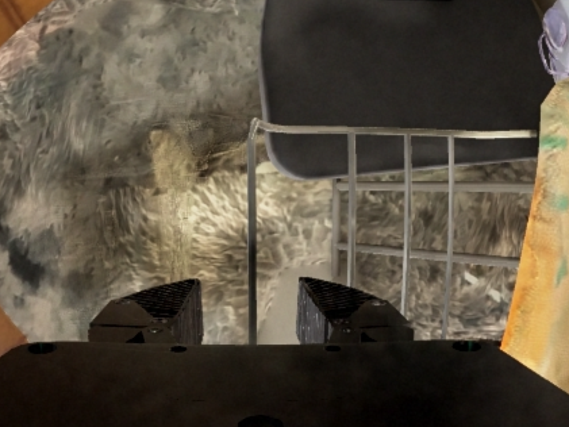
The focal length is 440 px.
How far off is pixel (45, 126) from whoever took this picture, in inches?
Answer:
35.1 inches
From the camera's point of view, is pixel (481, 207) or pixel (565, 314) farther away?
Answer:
Pixel (481, 207)
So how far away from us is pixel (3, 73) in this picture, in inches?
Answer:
34.3 inches
